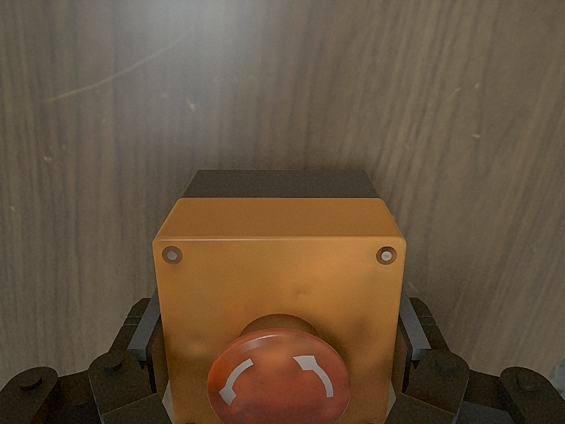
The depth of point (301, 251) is thirteen centimetres.
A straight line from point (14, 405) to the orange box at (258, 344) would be six centimetres long.
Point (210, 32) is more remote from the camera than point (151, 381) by six centimetres.
